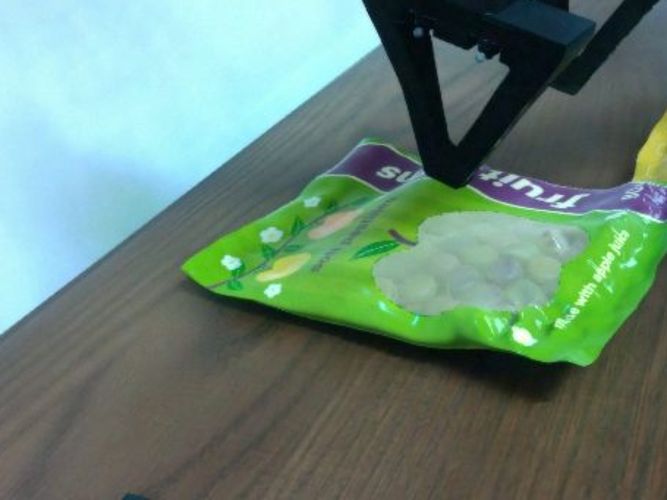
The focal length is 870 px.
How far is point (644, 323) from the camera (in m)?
0.319
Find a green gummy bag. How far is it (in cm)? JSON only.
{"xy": [342, 239], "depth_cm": 37.6}
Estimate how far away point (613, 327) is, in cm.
28.6
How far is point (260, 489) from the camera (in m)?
0.273
